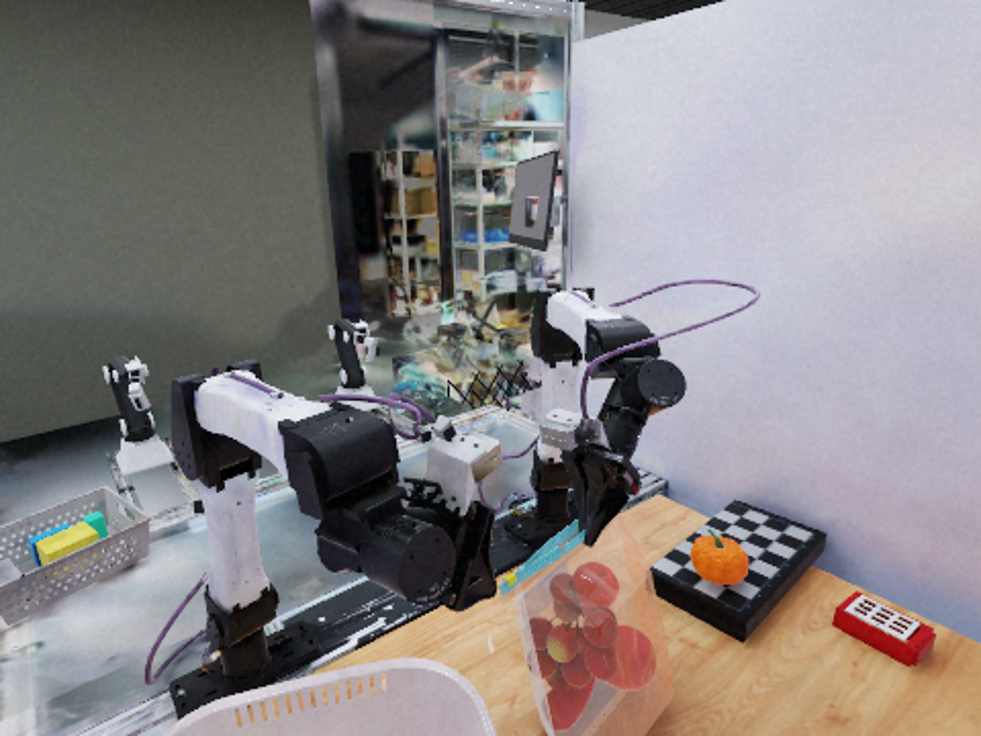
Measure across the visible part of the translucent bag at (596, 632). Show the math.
Actual size ≈ 17.3 cm
Opposite edges: (525, 656), (659, 611)
Size in the image = √((659 - 525)² + (656 - 611)²) = 141 px
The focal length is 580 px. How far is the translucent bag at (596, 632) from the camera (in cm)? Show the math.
Distance from the camera = focal length · actual size / size in the image = 580 · 17.3 / 141 = 71.2 cm
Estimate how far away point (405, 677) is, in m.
0.645
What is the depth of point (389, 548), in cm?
42.5
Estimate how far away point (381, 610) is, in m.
0.938
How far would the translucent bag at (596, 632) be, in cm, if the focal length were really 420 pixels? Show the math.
Distance from the camera = focal length · actual size / size in the image = 420 · 17.3 / 141 = 51.5 cm
